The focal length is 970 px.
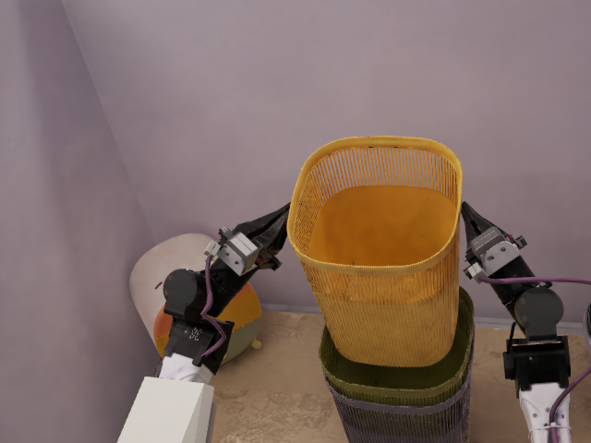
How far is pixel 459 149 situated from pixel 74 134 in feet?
2.346

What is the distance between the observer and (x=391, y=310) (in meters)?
1.406

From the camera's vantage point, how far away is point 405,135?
1761 mm

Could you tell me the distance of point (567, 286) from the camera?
193.8 centimetres

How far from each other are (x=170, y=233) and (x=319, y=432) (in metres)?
0.542

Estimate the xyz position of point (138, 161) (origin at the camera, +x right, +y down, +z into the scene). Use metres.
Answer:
(-0.319, -0.123, 1.969)

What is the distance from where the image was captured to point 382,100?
1718 mm

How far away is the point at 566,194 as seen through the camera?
5.812ft

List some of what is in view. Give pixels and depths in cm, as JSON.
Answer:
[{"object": "grey container", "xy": [460, 399], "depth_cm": 157.9}, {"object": "yellow basket", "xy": [401, 315], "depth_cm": 141.6}]

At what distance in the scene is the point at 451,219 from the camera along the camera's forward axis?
152.8 cm

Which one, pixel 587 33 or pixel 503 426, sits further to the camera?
pixel 503 426

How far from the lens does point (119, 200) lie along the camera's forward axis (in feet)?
6.505

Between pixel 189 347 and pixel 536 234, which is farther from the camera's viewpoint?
pixel 536 234

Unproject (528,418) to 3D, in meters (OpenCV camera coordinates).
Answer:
(0.302, 0.256, 1.252)

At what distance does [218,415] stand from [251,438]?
9.6 cm

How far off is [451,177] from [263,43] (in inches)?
17.77

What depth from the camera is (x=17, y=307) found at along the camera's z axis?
1.626 metres

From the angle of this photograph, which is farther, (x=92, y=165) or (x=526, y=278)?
(x=92, y=165)
